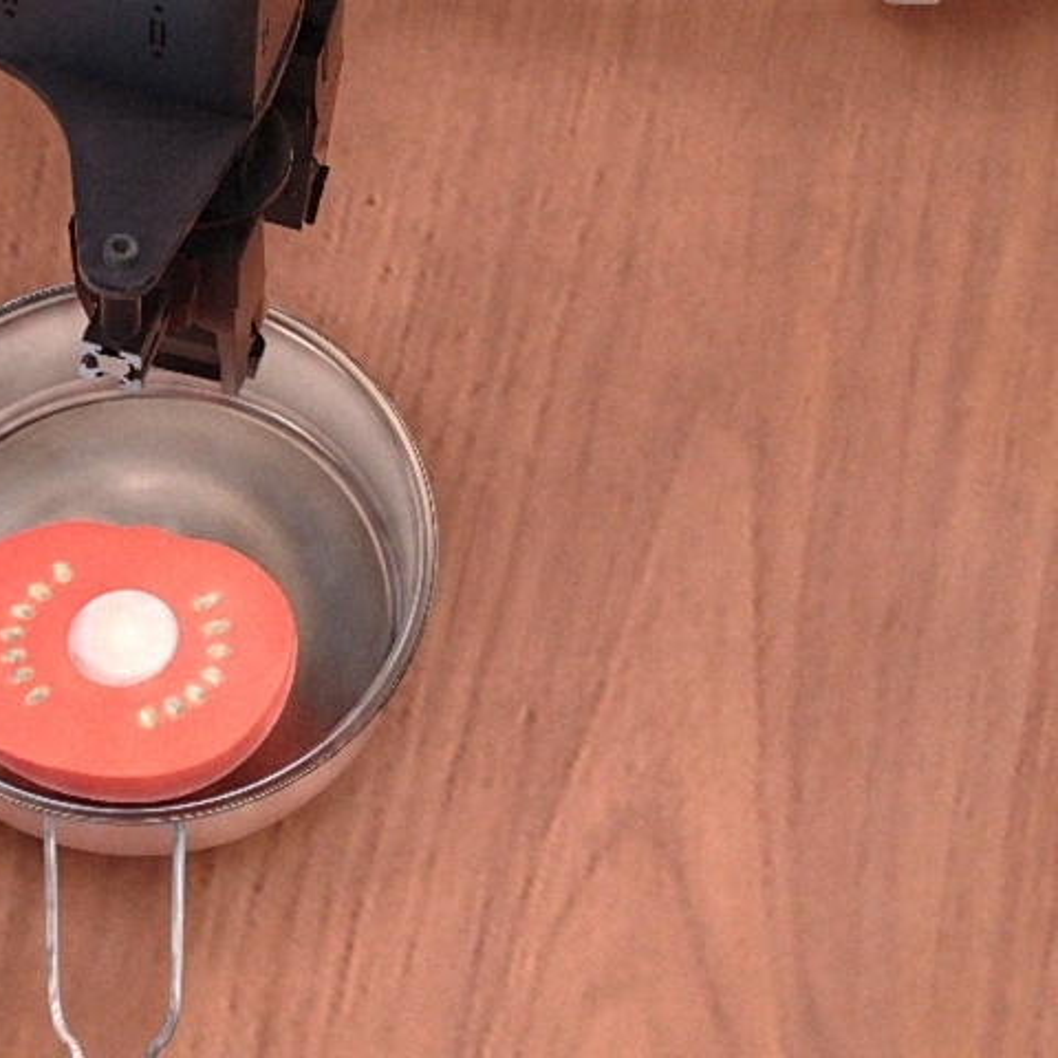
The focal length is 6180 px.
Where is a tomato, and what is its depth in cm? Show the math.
Position in the image: (47, 629)
Edge pixels: (83, 797), (137, 527)
Size in pixels = sqrt((137 - 83)**2 + (797 - 527)**2) = 275 px
Physical size ~ 4.7 cm
Distance from the camera = focal length * physical size / size in pixels = 6180 * 4.7 / 275 = 105.6 cm
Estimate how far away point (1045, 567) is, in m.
1.03
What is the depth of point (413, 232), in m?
1.06
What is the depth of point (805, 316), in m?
1.05
